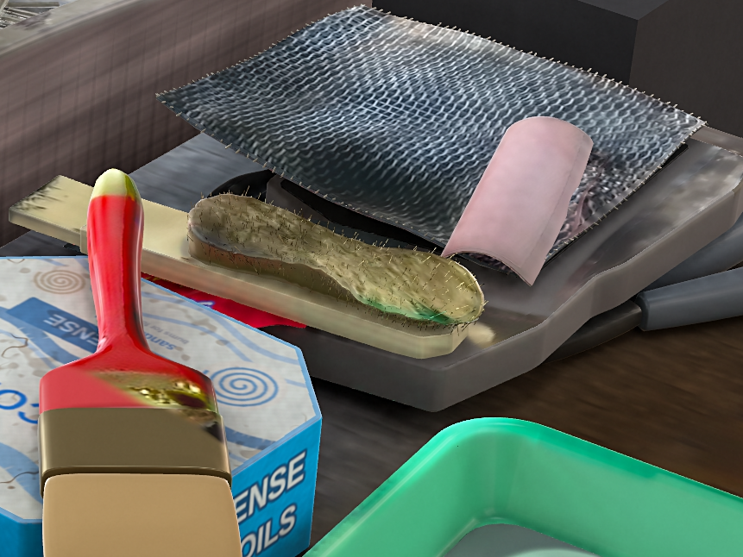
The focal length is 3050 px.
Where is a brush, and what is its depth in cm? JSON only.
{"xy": [405, 309], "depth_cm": 92.4}
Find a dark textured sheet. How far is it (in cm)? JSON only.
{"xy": [437, 108], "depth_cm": 106.8}
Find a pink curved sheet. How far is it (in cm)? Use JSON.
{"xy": [554, 161], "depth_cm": 101.9}
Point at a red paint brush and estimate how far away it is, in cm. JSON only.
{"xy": [143, 415], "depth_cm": 83.1}
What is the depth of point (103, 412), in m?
0.83
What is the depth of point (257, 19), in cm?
116.2
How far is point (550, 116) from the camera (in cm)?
106.2
